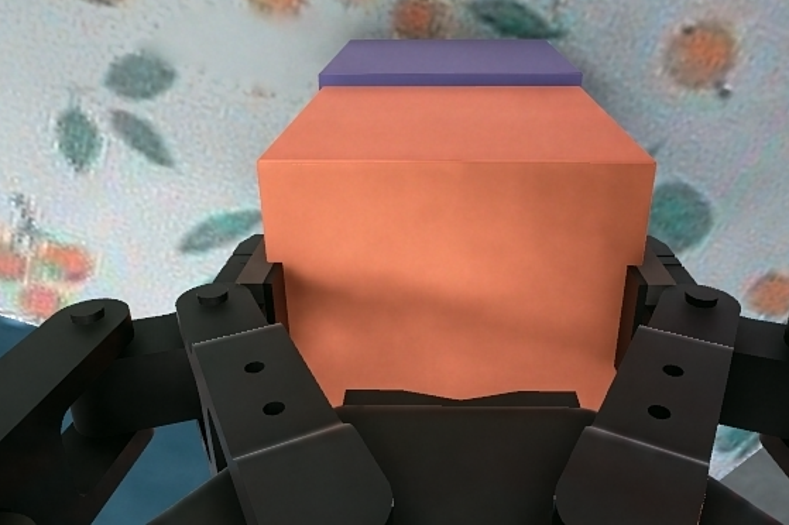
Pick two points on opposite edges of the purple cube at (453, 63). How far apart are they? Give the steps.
Actual span ≈ 7.0 cm
Edges: (326, 65), (570, 62)
Apparent span = sqrt((570 - 326)^2 + (65 - 62)^2) = 244 px
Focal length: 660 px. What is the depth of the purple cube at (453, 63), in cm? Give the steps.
Depth = focal length * actual span / apparent span = 660 * 7.0 / 244 = 18.9 cm
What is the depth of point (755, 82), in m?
0.242
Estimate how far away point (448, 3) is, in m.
0.234
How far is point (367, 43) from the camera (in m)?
0.231
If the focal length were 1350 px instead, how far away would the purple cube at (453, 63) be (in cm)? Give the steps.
Depth = focal length * actual span / apparent span = 1350 * 7.0 / 244 = 38.7 cm
